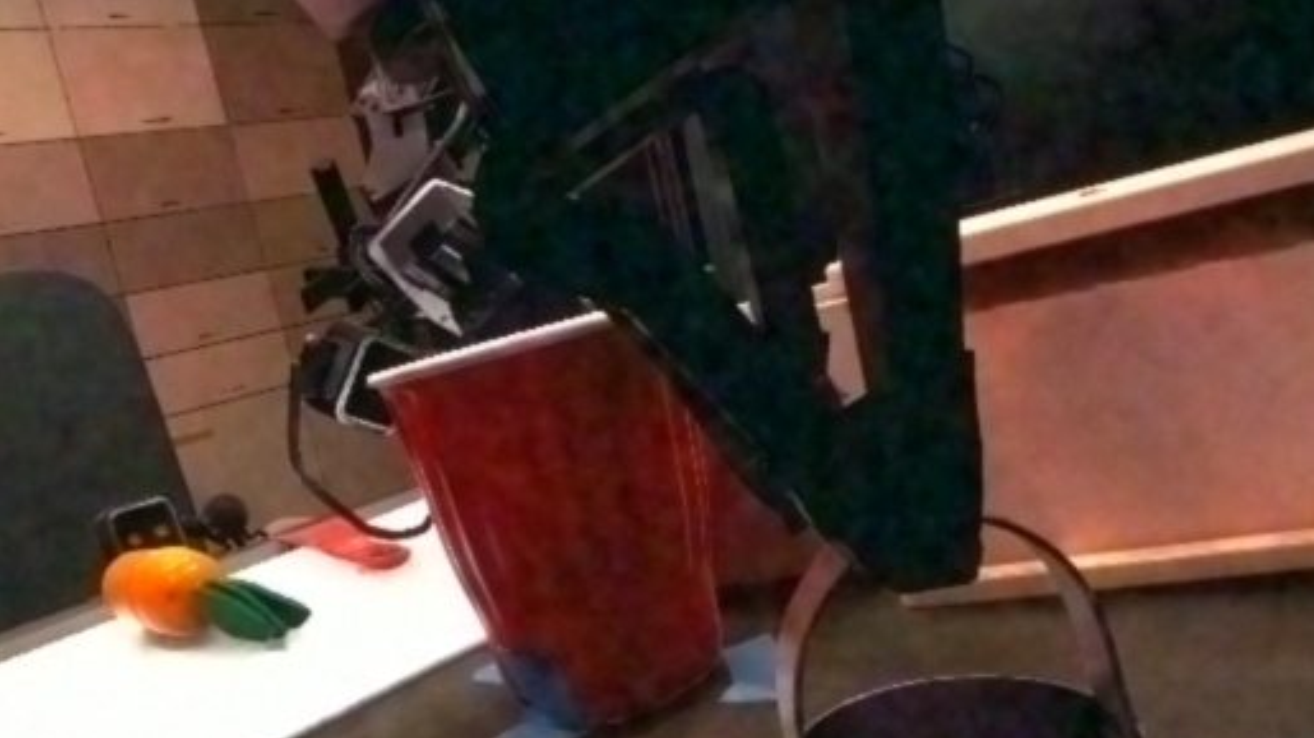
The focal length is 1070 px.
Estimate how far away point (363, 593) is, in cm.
50.0
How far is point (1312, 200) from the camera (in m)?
0.272
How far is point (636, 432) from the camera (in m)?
0.283
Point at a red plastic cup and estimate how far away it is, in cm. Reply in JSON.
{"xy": [529, 466], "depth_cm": 28.0}
